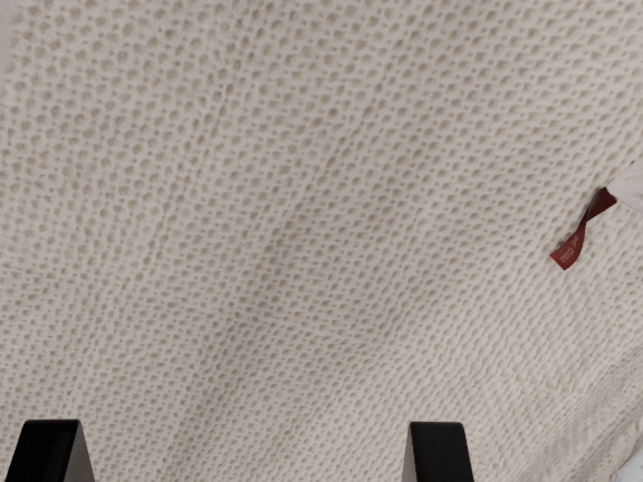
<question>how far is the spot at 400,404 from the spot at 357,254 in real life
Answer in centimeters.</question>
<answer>Best guess: 8.8cm.</answer>
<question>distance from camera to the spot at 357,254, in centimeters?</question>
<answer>The camera is 30.6cm from the spot at 357,254.</answer>
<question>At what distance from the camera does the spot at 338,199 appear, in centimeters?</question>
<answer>About 28.9cm.</answer>
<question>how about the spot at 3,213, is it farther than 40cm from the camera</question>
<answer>No</answer>
